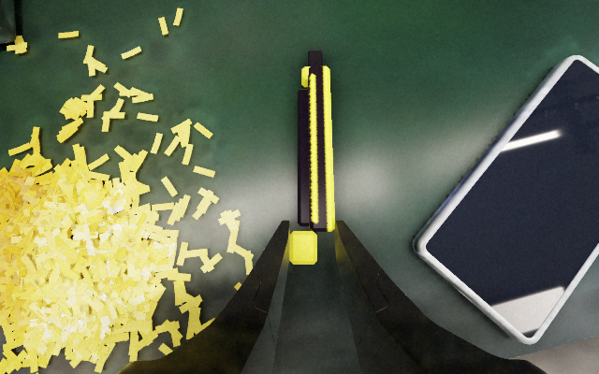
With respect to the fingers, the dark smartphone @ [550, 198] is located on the right.
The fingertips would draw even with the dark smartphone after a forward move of 16 mm.
